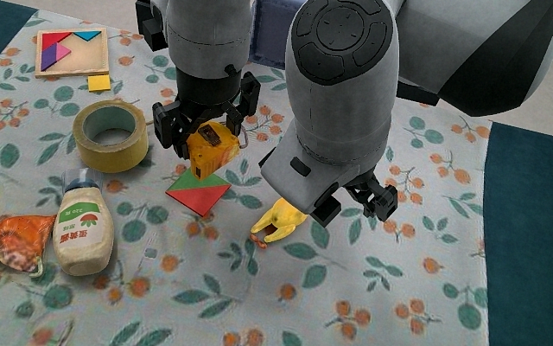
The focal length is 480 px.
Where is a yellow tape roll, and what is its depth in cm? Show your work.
Location: (136, 147)
Opposite edges: (102, 101), (120, 172)
Span in the image = √((120 - 102)² + (172 - 101)²) = 73 px
Real span ≈ 11.4 cm
Depth = focal length · real span / span in the image = 480 · 11.4 / 73 = 75.0 cm
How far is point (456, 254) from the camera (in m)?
0.72
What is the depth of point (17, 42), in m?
0.86
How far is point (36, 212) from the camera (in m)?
0.67
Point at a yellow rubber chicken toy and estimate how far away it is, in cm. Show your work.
Location: (278, 213)
Opposite edges: (267, 211), (289, 233)
Span in the image = √((289 - 267)² + (233 - 211)²) = 31 px
Real span ≈ 4.6 cm
Depth = focal length · real span / span in the image = 480 · 4.6 / 31 = 71.2 cm
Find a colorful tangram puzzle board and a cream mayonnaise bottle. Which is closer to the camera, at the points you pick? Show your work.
Colorful tangram puzzle board: pixel (81, 53), depth ≈ 86.4 cm
Cream mayonnaise bottle: pixel (92, 234), depth ≈ 62.0 cm
Comparison: 62.0 < 86.4
Closer to the camera: cream mayonnaise bottle
